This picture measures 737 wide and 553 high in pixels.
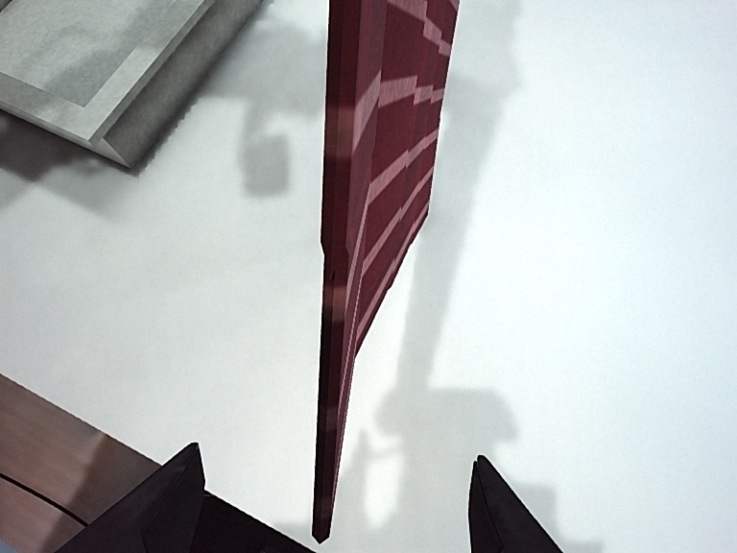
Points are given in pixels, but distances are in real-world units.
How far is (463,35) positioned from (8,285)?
0.441m

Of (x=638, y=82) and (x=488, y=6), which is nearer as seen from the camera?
(x=638, y=82)

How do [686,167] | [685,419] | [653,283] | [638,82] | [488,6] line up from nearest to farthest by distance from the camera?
[685,419] < [653,283] < [686,167] < [638,82] < [488,6]

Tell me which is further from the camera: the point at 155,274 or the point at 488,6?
the point at 488,6

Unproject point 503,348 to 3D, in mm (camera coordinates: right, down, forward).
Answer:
(93, 50, 324)

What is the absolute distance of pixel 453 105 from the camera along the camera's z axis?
40.2 cm

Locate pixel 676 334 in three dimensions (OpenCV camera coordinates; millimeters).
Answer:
(210, 40, 319)

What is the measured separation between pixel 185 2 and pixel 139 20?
11.7 centimetres

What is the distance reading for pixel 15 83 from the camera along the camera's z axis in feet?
1.184

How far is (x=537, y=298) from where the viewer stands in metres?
0.335

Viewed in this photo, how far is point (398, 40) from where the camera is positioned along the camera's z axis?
142 mm

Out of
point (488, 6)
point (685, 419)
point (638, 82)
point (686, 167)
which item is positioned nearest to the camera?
point (685, 419)

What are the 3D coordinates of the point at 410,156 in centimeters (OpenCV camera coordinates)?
(2.0, -5.6, 21.9)

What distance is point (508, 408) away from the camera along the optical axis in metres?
0.310

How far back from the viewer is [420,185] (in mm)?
290

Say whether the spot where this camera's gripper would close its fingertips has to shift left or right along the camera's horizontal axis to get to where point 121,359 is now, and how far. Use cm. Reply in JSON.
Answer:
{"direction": "left", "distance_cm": 17.3}

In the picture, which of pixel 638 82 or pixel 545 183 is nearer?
pixel 545 183

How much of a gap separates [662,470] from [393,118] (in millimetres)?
278

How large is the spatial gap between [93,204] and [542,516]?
410 mm

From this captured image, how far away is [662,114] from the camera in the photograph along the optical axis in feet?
1.255

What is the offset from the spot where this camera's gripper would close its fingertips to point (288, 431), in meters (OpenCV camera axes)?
(-0.047, 0.062, 0.211)

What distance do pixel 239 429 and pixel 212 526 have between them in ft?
2.197

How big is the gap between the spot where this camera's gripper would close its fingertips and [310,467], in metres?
0.220

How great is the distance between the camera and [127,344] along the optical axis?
13.62 inches

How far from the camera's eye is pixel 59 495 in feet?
3.350

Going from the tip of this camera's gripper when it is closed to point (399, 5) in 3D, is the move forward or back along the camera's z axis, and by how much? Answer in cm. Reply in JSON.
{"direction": "forward", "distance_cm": 3.0}

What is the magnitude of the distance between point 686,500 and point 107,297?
419 mm
